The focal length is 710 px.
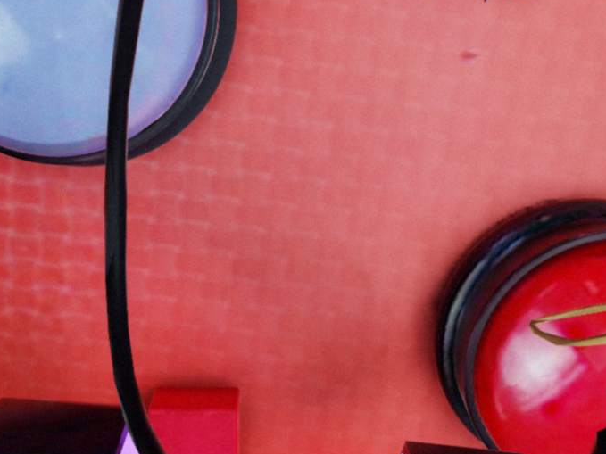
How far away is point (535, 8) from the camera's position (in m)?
0.188

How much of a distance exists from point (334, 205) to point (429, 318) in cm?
4.4

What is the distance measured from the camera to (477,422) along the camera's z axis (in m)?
0.188

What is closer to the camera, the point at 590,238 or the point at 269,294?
the point at 590,238

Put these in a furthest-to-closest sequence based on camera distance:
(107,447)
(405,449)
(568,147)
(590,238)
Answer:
(568,147)
(590,238)
(405,449)
(107,447)

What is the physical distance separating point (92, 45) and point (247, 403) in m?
0.114

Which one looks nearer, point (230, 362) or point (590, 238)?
point (590, 238)

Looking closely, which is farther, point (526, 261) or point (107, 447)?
point (526, 261)

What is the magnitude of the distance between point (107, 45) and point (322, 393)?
0.387 feet

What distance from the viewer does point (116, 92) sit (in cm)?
10.4

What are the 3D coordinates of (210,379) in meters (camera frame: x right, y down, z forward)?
(-0.028, 0.045, 0.210)

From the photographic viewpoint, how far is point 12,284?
20.0 cm

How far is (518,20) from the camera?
188 millimetres

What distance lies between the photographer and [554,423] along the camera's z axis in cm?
17.7

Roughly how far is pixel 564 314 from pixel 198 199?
0.367 feet

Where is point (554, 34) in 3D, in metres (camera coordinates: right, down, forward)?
(0.066, -0.051, 0.189)

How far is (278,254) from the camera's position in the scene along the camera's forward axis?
0.660ft

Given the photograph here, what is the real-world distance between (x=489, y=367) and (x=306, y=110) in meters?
0.082

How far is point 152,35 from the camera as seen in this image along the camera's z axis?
6.01 inches

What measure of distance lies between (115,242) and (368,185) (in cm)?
9.8

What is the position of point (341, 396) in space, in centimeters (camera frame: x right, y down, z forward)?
(1.1, 5.1, 21.2)

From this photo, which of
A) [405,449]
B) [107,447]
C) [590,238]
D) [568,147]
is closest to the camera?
[107,447]

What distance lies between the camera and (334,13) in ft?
0.610
